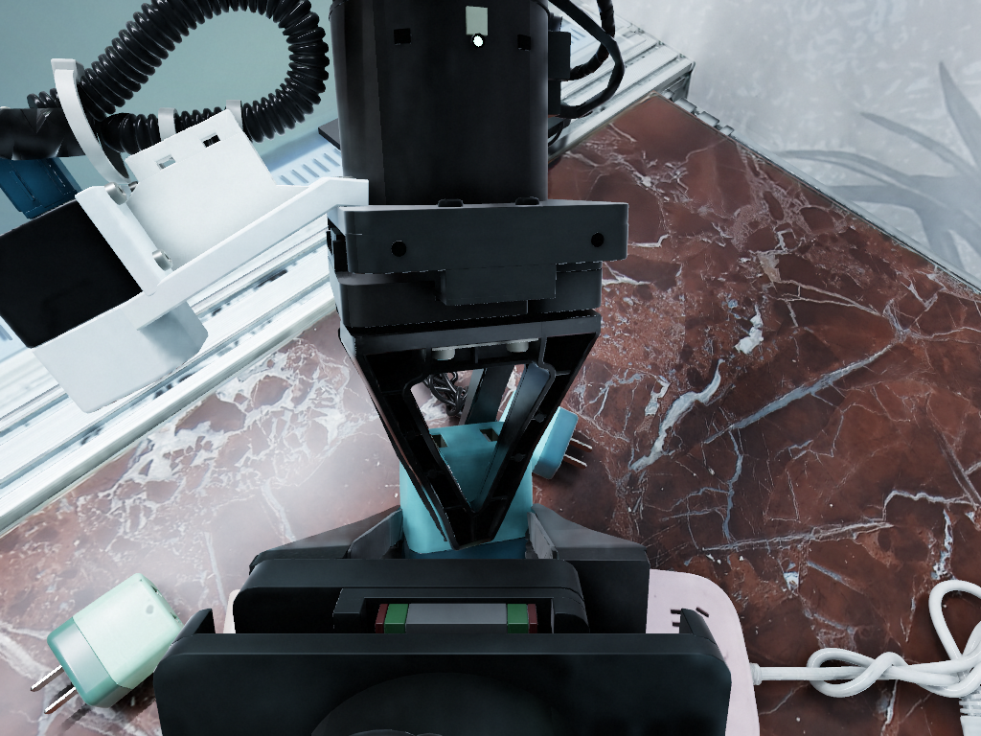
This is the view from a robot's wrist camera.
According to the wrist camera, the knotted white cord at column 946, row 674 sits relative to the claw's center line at 14.6 centimetres down.
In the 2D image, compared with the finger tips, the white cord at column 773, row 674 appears lower.
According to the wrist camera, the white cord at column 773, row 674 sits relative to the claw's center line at 13.6 centimetres down.
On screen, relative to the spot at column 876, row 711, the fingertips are higher.
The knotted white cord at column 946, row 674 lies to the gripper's right.
